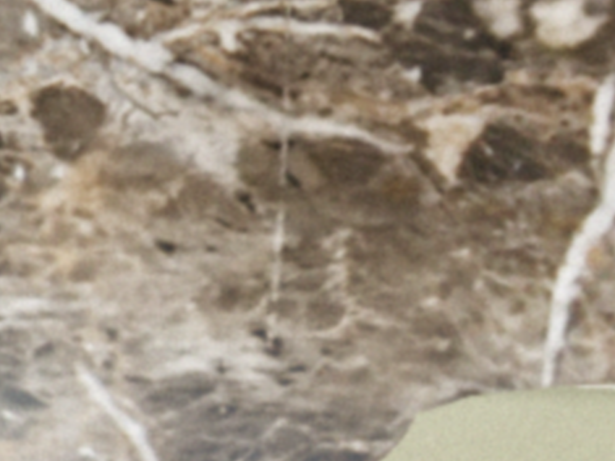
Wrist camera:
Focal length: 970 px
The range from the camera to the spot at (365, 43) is 0.22 m.
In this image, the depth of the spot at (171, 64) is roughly 0.21 m.
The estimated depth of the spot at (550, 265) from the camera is 0.23 m.
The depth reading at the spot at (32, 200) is 0.21 m.
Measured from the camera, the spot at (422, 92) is 0.22 m away.
